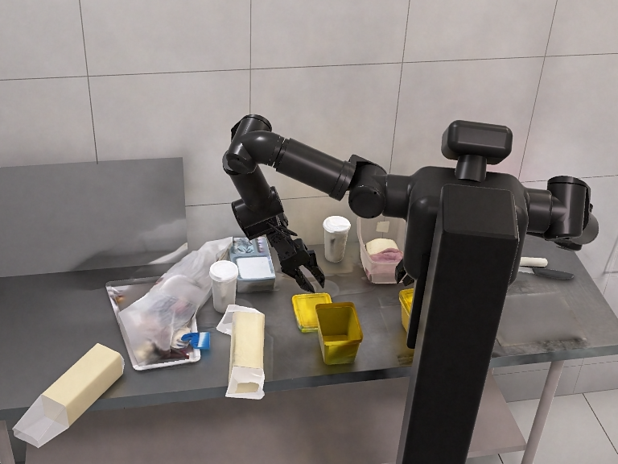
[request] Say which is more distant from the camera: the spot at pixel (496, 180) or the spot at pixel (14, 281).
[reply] the spot at pixel (14, 281)
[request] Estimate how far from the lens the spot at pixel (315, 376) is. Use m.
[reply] 2.38 m
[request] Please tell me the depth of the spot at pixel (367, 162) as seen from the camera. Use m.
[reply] 2.08 m
